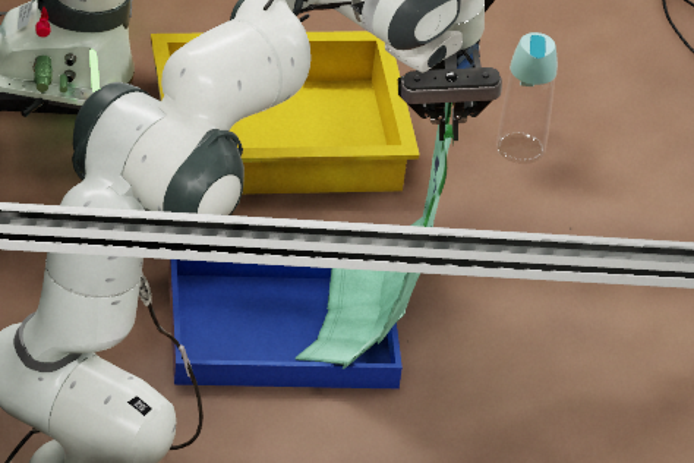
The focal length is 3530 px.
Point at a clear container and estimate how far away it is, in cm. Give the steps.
Position in the image: (521, 117)
Edge pixels: (501, 115), (550, 123)
Span in pixels = sqrt((550 - 501)**2 + (123 - 115)**2) = 50 px
Physical span ~ 7.2 cm
Depth = focal length * physical span / span in pixels = 3530 * 7.2 / 50 = 508.3 cm
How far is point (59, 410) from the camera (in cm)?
410.4
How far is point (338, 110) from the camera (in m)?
5.19
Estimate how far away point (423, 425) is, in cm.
470.7
